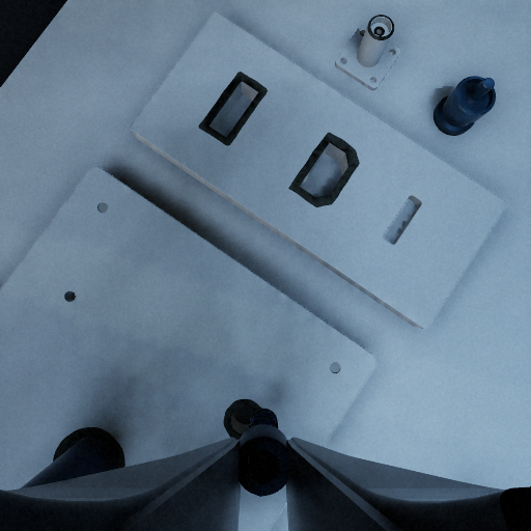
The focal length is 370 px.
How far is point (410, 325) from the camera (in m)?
0.127
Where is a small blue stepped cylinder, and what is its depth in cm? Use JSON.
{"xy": [448, 112], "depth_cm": 12.5}
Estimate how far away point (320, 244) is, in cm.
12.0
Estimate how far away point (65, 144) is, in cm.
13.1
